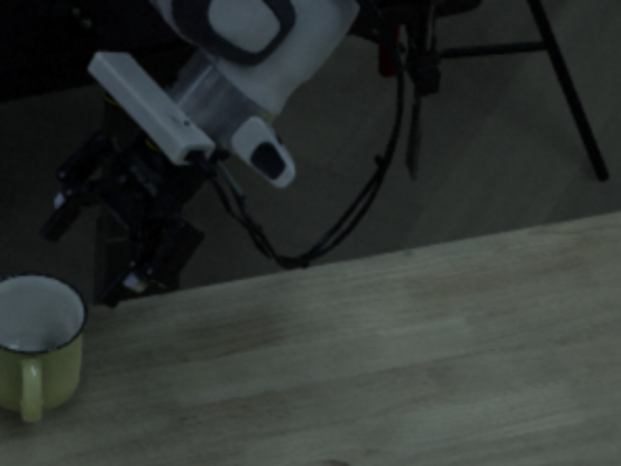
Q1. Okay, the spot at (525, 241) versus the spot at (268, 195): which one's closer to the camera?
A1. the spot at (525, 241)

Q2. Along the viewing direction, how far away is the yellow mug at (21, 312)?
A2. 272 cm

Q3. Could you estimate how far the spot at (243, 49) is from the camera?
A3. 256 cm

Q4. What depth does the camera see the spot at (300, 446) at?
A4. 269 cm

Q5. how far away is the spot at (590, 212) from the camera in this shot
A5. 394 cm

